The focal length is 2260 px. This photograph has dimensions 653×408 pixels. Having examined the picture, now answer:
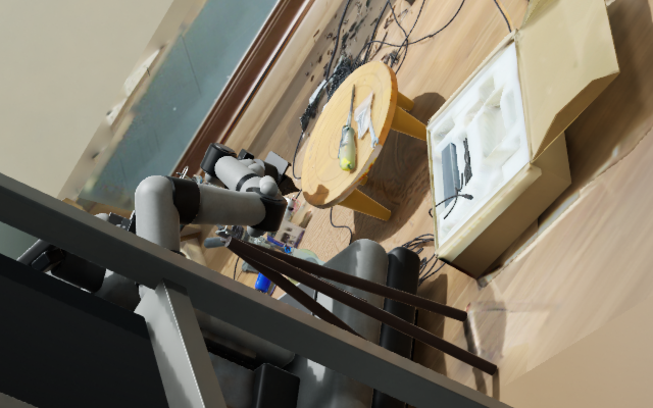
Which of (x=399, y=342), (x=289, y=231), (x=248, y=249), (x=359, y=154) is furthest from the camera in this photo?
(x=289, y=231)

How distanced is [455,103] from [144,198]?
730 millimetres

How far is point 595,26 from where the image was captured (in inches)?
166.93

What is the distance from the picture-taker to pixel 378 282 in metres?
4.448

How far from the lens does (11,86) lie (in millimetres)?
5316

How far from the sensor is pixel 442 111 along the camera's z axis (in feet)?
15.218

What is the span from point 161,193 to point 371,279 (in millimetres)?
470

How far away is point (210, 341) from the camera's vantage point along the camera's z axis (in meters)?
4.384

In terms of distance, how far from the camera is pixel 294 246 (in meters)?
5.234

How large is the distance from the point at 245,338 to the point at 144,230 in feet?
1.048

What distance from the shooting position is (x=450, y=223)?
174.43 inches

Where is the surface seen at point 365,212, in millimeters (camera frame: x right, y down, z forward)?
(85, 19, 4858)

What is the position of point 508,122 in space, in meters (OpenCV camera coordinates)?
(0.354, -0.158, 4.385)

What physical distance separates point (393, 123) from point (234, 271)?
84.4cm

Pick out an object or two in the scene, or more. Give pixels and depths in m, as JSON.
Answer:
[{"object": "brown cardboard box", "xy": [570, 35], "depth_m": 4.306}, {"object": "round wooden stool", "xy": [332, 179], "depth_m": 4.856}, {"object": "dark brown tripod", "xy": [270, 264], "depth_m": 4.114}, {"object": "green handled screwdriver", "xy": [350, 159], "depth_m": 4.767}]

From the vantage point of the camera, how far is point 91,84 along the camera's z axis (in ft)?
17.581

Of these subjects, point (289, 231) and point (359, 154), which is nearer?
point (359, 154)

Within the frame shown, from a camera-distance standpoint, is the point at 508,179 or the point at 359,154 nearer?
the point at 508,179
